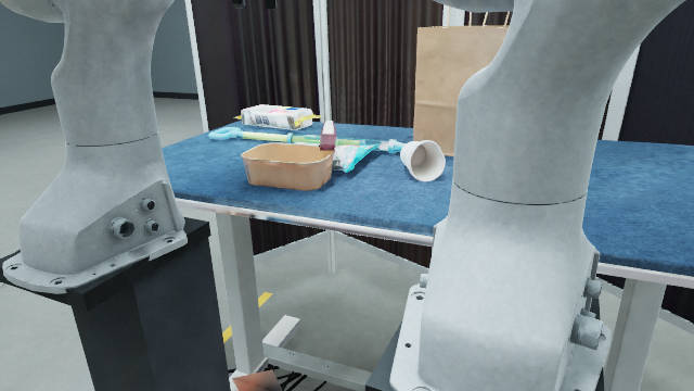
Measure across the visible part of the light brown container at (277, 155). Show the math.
True size ≈ 16.2 cm
Edges: (244, 162), (331, 169)
Apparent size = √((331 - 244)² + (169 - 162)²) = 87 px
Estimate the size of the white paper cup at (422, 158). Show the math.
True size ≈ 7.1 cm
Edges: (408, 169), (440, 147)
Apparent size = √((440 - 408)² + (169 - 147)²) = 39 px
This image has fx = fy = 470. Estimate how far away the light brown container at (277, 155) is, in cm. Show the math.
Distance from the camera = focal length × true size / apparent size = 470 × 16.2 / 87 = 87.5 cm
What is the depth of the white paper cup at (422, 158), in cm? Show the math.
Distance from the camera = focal length × true size / apparent size = 470 × 7.1 / 39 = 85.6 cm
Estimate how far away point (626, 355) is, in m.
0.912
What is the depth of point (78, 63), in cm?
51.7
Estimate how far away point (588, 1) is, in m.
0.278
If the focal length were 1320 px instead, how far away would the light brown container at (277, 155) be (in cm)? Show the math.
Distance from the camera = focal length × true size / apparent size = 1320 × 16.2 / 87 = 245.8 cm
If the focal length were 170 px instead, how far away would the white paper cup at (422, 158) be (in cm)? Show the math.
Distance from the camera = focal length × true size / apparent size = 170 × 7.1 / 39 = 30.9 cm
